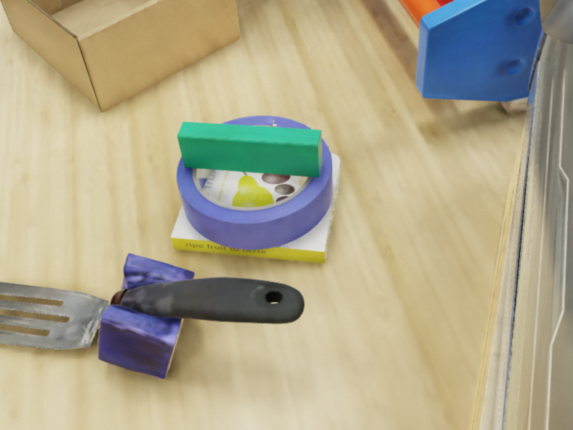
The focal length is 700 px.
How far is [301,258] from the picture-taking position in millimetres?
446

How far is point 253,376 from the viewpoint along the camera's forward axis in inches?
15.49

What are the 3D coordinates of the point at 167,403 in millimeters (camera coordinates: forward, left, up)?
(385, 67, -106)

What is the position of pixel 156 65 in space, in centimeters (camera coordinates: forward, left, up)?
(57.7, 10.8, 12.4)

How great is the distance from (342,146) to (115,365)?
9.19 inches

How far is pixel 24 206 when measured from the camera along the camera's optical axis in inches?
19.66

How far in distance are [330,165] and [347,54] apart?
7.10 inches

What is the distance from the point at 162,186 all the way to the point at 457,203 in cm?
20.7

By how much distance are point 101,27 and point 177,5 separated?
0.225 ft

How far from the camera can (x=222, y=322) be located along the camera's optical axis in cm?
42.0

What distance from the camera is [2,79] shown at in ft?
2.00

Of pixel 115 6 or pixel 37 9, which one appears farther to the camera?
pixel 115 6

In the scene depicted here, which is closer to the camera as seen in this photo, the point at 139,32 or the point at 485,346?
the point at 485,346

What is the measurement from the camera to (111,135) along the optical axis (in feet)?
1.80

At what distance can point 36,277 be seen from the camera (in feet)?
1.49

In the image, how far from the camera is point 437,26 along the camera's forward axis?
1.513 ft

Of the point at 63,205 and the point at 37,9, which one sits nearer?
the point at 63,205
